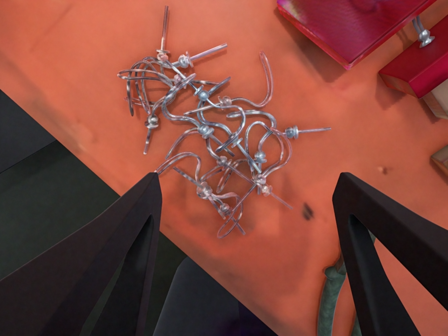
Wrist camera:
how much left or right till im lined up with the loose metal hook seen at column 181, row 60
0.033 meters left
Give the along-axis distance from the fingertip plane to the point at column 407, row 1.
around 0.080 meters
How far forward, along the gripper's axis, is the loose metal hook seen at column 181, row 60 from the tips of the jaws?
around 0.089 meters
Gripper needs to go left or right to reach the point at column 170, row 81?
left
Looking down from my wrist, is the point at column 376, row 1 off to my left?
no
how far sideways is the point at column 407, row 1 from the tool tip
0.078 meters right
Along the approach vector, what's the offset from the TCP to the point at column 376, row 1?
around 0.085 meters
